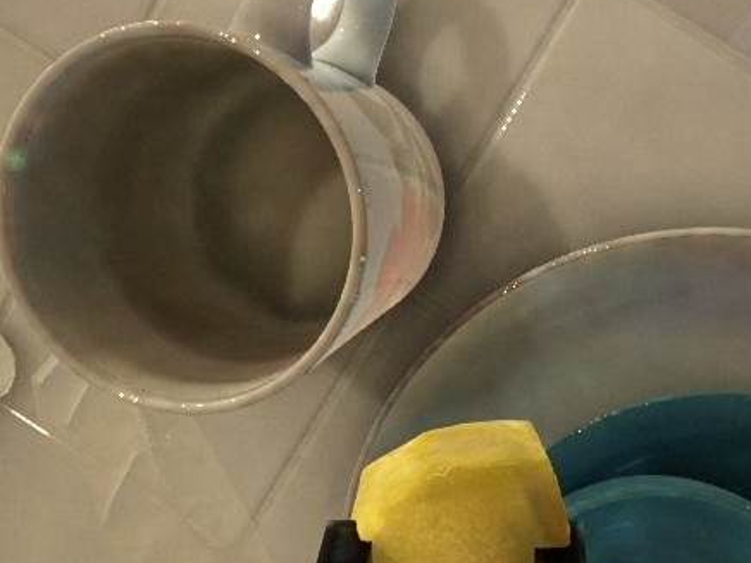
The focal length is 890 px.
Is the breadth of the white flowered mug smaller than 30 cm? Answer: Yes.
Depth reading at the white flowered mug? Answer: 27.4 cm.
